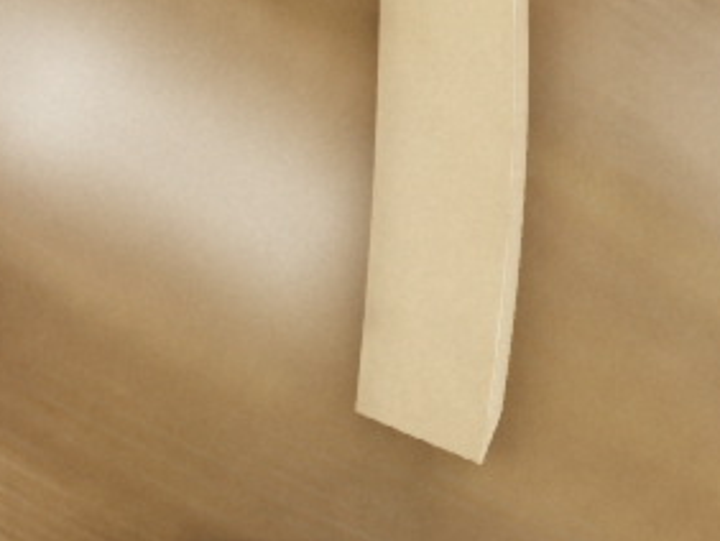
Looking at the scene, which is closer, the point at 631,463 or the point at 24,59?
the point at 24,59

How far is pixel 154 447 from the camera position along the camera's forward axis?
10.7 cm

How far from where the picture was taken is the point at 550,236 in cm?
11.5

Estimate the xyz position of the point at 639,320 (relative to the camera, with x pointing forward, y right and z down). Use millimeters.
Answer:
(120, 52, 9)

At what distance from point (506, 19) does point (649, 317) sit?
0.209 ft

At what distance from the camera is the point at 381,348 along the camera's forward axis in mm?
107

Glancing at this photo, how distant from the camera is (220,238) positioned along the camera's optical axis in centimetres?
10.5

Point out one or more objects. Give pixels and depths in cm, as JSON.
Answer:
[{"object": "wooden triangular prism", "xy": [417, 289], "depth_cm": 10.1}]

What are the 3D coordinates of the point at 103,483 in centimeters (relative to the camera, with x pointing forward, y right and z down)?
(10.6, -4.3, 3.7)

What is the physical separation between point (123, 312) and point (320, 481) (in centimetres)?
4.4

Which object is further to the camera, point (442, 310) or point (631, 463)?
point (631, 463)

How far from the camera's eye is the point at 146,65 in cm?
10.1

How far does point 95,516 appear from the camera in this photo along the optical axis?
107 millimetres

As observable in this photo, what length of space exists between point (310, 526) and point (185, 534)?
22 millimetres

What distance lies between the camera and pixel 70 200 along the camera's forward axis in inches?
3.96

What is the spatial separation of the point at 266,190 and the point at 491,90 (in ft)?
0.13

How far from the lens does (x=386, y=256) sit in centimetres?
10.6
